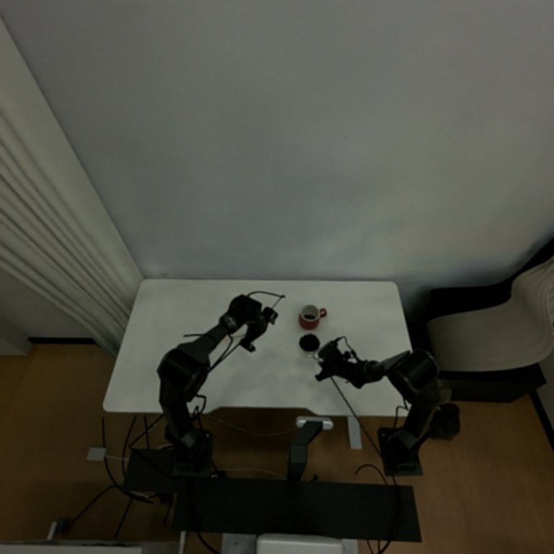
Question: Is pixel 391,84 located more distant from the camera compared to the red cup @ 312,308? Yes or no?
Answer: no

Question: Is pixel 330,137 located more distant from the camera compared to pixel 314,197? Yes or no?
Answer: no

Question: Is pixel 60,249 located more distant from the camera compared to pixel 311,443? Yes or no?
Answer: no

